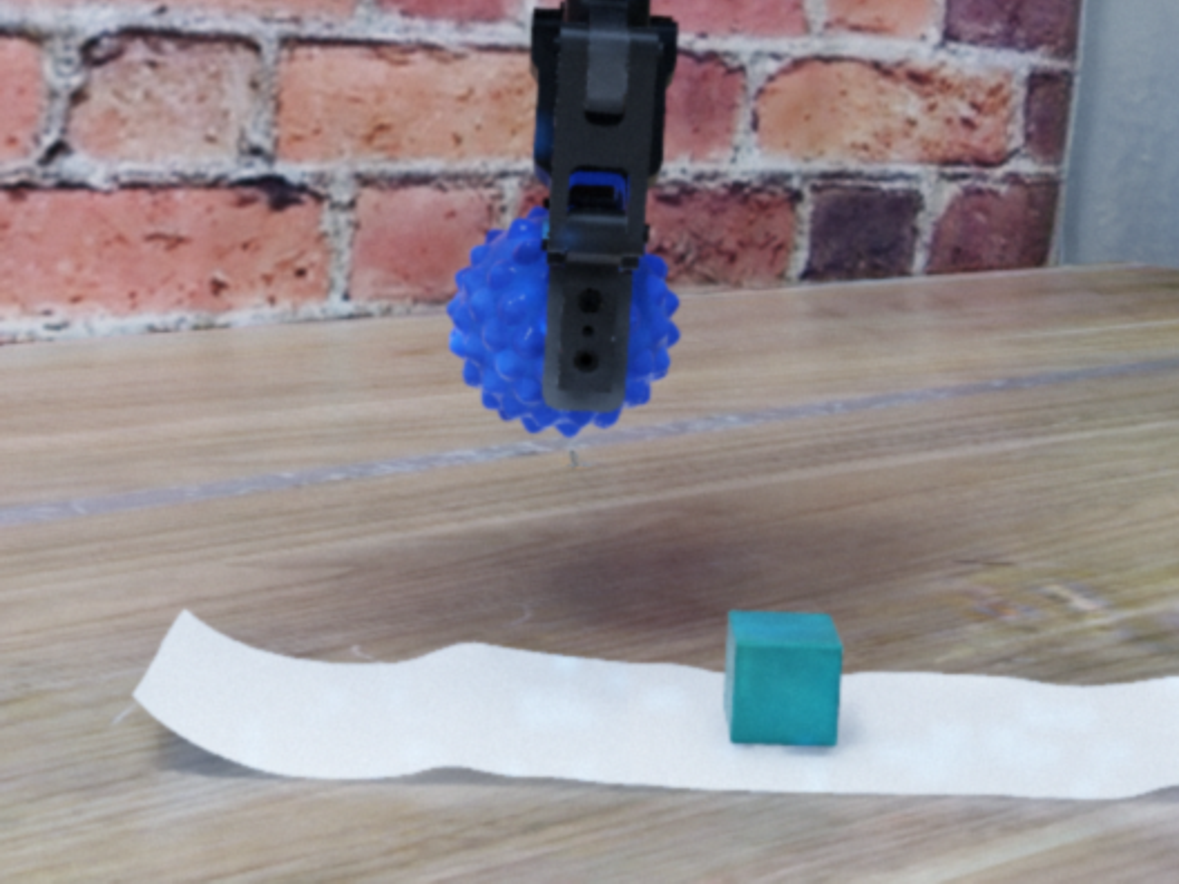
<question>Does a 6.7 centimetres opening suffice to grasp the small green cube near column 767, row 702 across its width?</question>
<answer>yes</answer>
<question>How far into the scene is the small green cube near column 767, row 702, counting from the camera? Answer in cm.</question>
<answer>54.1 centimetres</answer>
